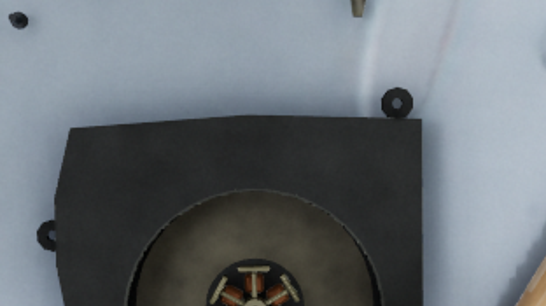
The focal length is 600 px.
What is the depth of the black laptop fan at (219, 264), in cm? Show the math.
Real size ~ 8.6 cm
Endpoints: (56, 264), (423, 264)
Size in the image = 423 - 56 = 367 px
Depth = focal length * real size / size in the image = 600 * 8.6 / 367 = 14.1 cm
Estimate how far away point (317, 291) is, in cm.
15.2
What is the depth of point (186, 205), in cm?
13.9
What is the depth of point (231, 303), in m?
0.149
